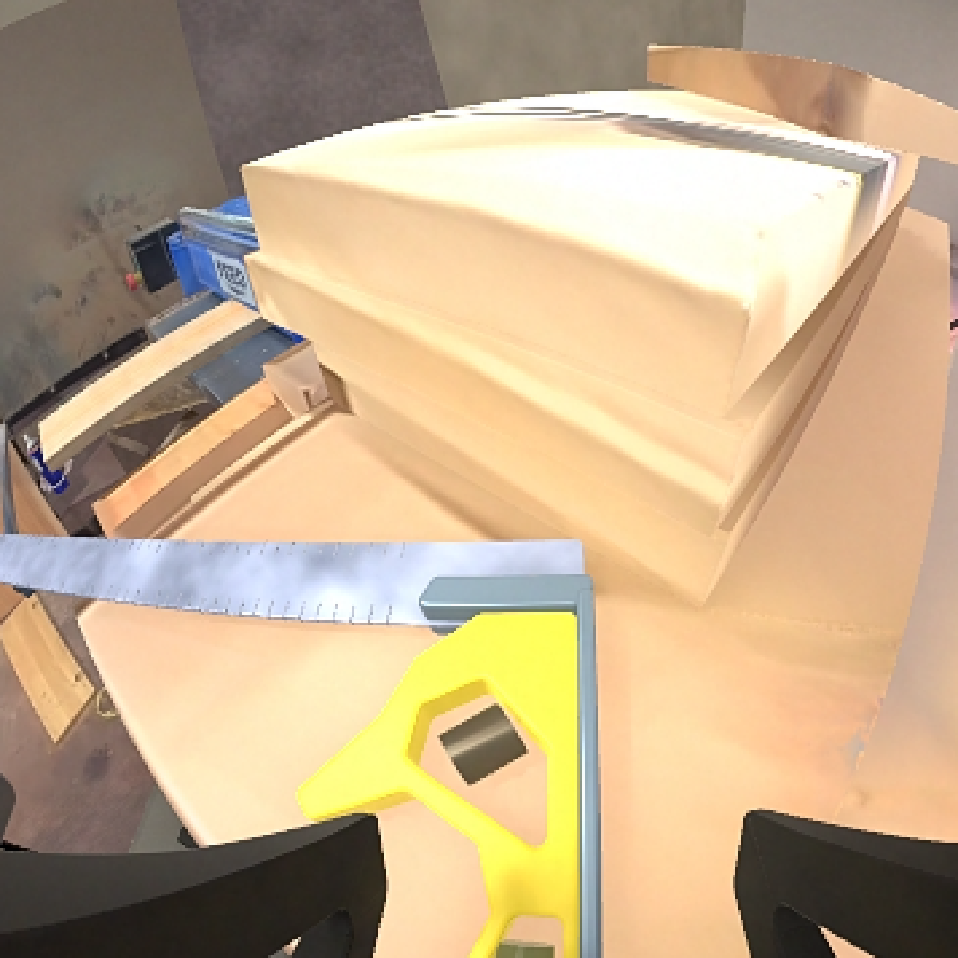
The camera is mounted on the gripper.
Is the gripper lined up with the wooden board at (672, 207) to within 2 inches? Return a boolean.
false
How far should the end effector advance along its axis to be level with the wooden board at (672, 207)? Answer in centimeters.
0.9 centimeters more.
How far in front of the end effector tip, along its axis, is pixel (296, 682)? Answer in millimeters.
59 millimeters.
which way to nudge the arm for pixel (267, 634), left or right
Left, I think.
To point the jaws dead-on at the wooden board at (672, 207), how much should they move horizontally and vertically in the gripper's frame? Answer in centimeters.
Go 1.7 centimeters to the right and 9.3 centimeters up.
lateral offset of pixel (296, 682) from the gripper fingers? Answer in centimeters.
Around 6.6 centimeters to the left.
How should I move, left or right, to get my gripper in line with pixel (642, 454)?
Pretty sure it's right.
